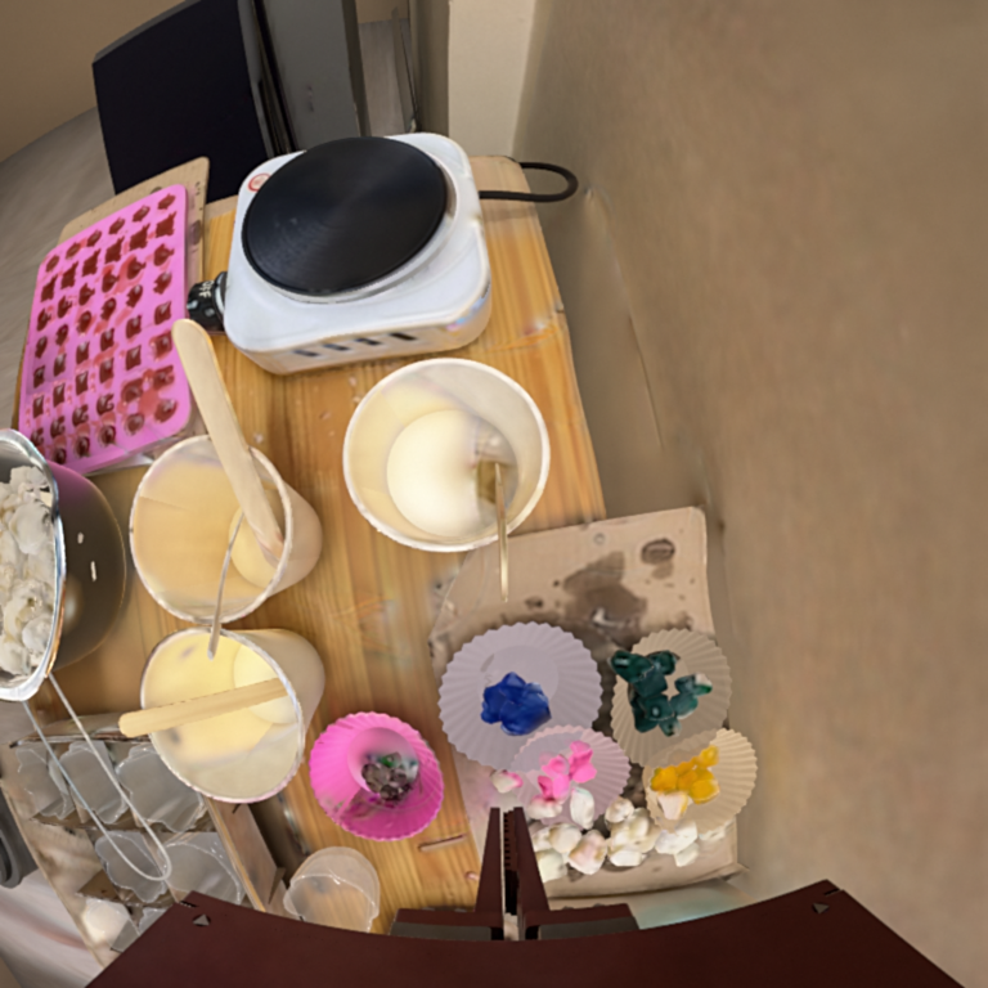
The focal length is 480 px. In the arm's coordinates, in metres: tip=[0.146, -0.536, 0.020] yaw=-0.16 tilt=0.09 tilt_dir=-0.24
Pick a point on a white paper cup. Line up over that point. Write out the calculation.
White paper cup: pixel (456, 420)
Spot straight below the gripper: (489, 754)
Error right in the picture ≈ -0.018 m
Error up in the picture ≈ 0.180 m
Picture right, in the arm's axes = (cos(yaw), sin(yaw)) = (cos(-0.16), sin(-0.16)) = (0.987, -0.159)
Picture up, in the arm's axes = (-sin(yaw), cos(yaw)) = (0.159, 0.987)
Move = error right · picture right + error up · picture up = -0.018 · (0.987, -0.159) + 0.180 · (0.159, 0.987) = (0.011, 0.181) m
Target = tip + move = (0.146, -0.536) + (0.011, 0.181) = (0.157, -0.355) m
Distance to move = √(0.011² + 0.181²) = 0.181 m
Already lined up (within 0.02 m)? 0.181 ≥ 0.02, so no
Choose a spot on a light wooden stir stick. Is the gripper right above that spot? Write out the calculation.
Light wooden stir stick: pixel (233, 697)
Spot straight below the gripper: (489, 754)
Error right in the picture ≈ -0.129 m
Error up in the picture ≈ 0.037 m
Picture right, in the arm's axes = (cos(yaw), sin(yaw)) = (cos(-0.16), sin(-0.16)) = (0.987, -0.159)
Picture up, in the arm's axes = (-sin(yaw), cos(yaw)) = (0.159, 0.987)
Move = error right · picture right + error up · picture up = -0.129 · (0.987, -0.159) + 0.037 · (0.159, 0.987) = (-0.121, 0.057) m
Target = tip + move = (0.146, -0.536) + (-0.121, 0.057) = (0.025, -0.479) m
Distance to move = √((-0.121)² + 0.057²) = 0.134 m
Lined up (within 0.02 m)? 0.134 ≥ 0.02, so no
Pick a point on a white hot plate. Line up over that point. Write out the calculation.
White hot plate: pixel (323, 233)
Spot straight below the gripper: (489, 754)
Error right in the picture ≈ -0.093 m
Error up in the picture ≈ 0.280 m
Picture right, in the arm's axes = (cos(yaw), sin(yaw)) = (cos(-0.16), sin(-0.16)) = (0.987, -0.159)
Picture up, in the arm's axes = (-sin(yaw), cos(yaw)) = (0.159, 0.987)
Move = error right · picture right + error up · picture up = -0.093 · (0.987, -0.159) + 0.280 · (0.159, 0.987) = (-0.047, 0.291) m
Target = tip + move = (0.146, -0.536) + (-0.047, 0.291) = (0.099, -0.245) m
Distance to move = √((-0.047)² + 0.291²) = 0.295 m
Already lined up (within 0.02 m)? 0.295 ≥ 0.02, so no
